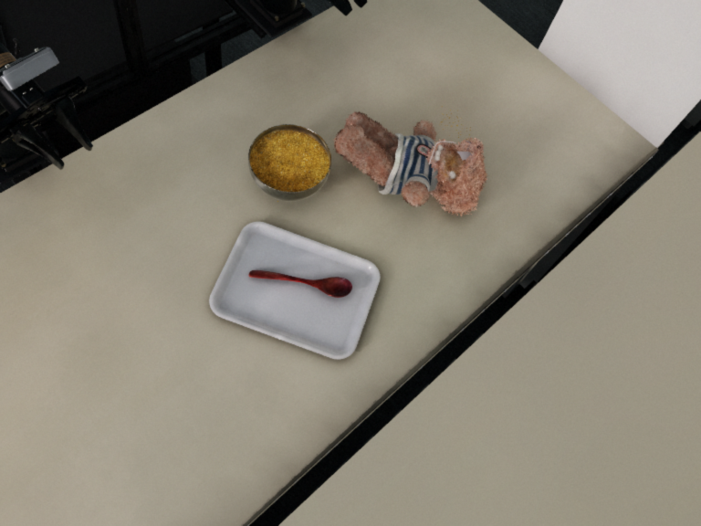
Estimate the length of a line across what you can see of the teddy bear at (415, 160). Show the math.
Actual size ≈ 28.7 cm
Edges: (340, 130), (482, 188)
Size in the image = √((482 − 340)² + (188 − 130)²) = 153 px
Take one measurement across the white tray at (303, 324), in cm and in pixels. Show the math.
Actual size ≈ 26.0 cm
Edges: (225, 263), (367, 315)
Size in the image = √((367 − 225)² + (315 − 263)²) = 151 px
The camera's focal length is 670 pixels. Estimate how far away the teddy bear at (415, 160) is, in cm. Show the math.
Distance = focal length × actual size / size in the image = 670 × 28.7 / 153 = 125.7 cm
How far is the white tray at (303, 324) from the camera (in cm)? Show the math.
Distance = focal length × actual size / size in the image = 670 × 26.0 / 151 = 115.4 cm
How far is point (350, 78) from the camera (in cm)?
139.8
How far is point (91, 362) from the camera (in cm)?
106.3
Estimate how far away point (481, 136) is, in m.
1.375
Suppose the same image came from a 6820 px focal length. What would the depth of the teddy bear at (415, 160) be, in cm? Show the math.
Distance = focal length × actual size / size in the image = 6820 × 28.7 / 153 = 1279.3 cm
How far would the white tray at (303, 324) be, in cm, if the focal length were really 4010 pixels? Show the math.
Distance = focal length × actual size / size in the image = 4010 × 26.0 / 151 = 690.5 cm
